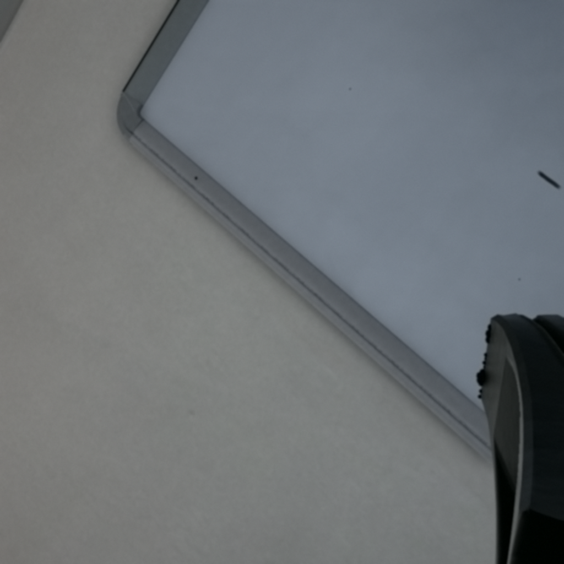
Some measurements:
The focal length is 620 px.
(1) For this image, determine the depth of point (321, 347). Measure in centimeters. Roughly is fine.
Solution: Point (321, 347) is at a depth of 33cm.
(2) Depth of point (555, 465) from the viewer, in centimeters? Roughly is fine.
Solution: The distance between the camera and point (555, 465) comes out to 7cm.
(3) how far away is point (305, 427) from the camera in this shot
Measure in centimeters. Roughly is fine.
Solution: The camera depth at point (305, 427) is 34cm.
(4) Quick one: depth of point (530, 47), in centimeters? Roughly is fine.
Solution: The distance from the camera to point (530, 47) is 28cm.
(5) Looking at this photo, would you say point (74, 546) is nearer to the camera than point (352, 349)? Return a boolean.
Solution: False
